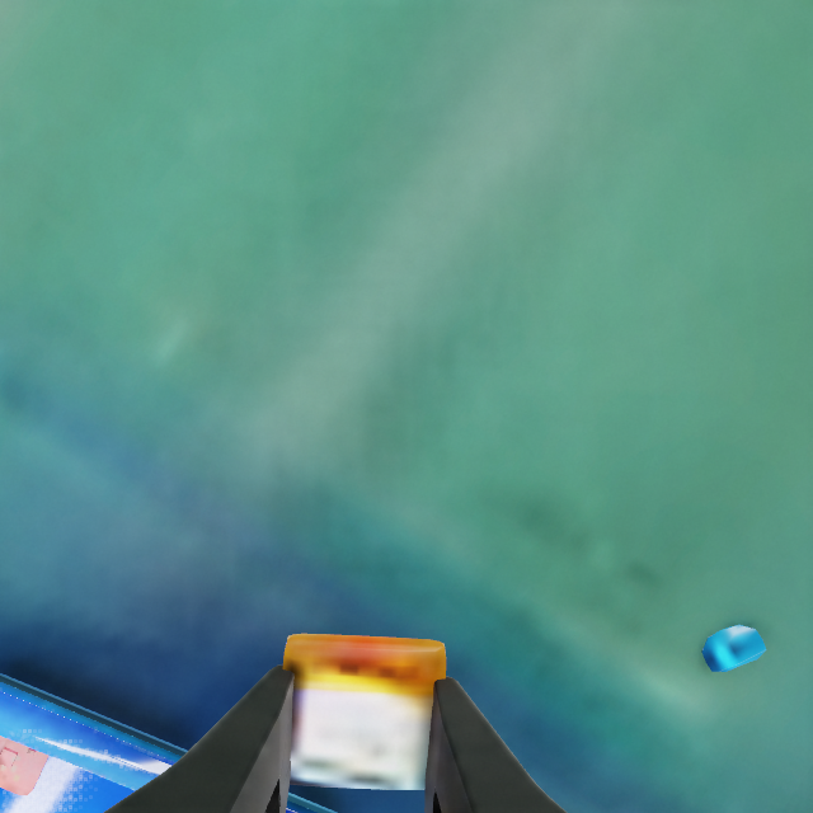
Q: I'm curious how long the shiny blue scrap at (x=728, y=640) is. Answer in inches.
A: 0.5 in.
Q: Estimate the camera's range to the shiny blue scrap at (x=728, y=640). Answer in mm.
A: 177 mm.
